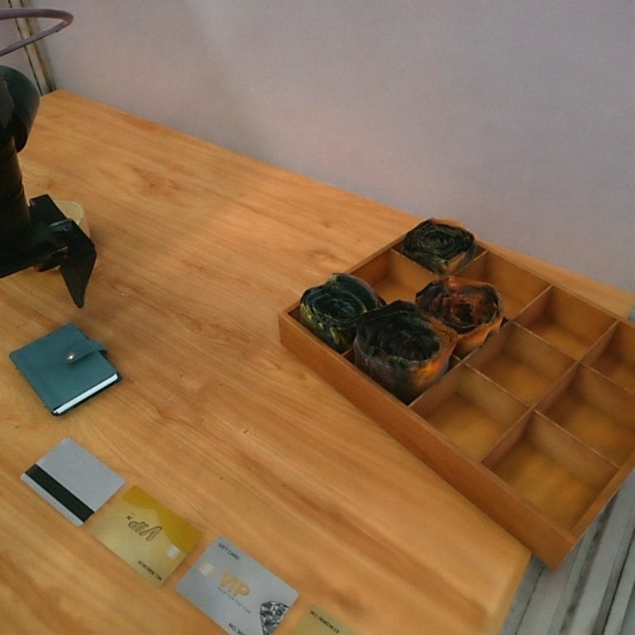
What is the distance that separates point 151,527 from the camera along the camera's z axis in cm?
49.8

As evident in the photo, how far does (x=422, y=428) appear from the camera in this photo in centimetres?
51.3

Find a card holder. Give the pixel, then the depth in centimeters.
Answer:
(54,378), 60.1 centimeters

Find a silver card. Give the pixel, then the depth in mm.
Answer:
(241,606), 452 mm

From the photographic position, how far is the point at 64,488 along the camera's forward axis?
52.6cm

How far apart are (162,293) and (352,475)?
1.114 ft

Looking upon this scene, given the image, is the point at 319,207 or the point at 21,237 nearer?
the point at 21,237

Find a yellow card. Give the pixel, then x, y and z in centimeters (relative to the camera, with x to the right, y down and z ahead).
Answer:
(169, 542), at (-12.6, 19.1, 48.9)

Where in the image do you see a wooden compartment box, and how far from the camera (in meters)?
[550, 381], 0.607 meters

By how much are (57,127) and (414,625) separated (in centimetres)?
98.9

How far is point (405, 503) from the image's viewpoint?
1.687 feet

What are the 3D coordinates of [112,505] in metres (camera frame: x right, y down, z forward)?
(-0.183, 0.168, 0.515)

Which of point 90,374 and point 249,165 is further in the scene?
point 249,165

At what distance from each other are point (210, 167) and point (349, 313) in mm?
443

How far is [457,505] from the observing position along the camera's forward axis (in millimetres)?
513

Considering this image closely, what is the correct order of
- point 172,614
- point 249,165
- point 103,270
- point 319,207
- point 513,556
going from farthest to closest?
point 249,165 → point 319,207 → point 103,270 → point 513,556 → point 172,614

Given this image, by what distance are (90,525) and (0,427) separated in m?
0.156

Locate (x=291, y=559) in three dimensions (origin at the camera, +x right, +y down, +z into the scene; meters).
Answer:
(-0.022, 0.201, 0.480)

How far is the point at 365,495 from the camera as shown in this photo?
1.707ft

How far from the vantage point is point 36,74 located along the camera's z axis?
1.127 m

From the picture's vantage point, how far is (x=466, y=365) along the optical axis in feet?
1.856
